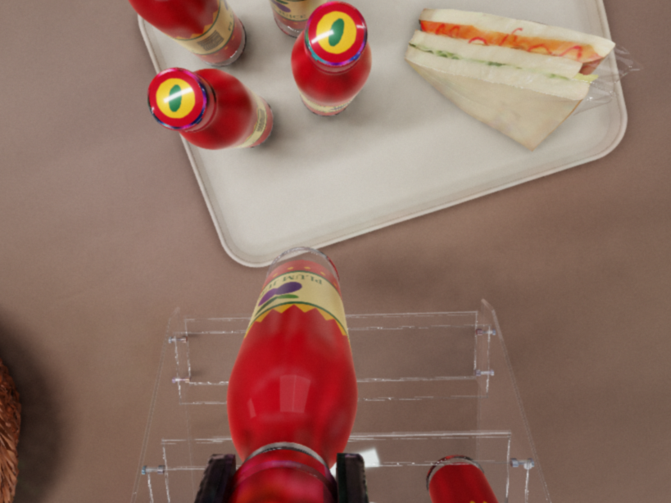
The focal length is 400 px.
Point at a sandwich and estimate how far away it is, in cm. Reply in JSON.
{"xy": [523, 92], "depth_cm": 27.4}
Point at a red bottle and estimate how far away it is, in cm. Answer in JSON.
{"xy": [300, 407], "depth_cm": 11.8}
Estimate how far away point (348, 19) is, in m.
0.17
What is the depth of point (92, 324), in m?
0.40
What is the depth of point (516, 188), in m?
0.37
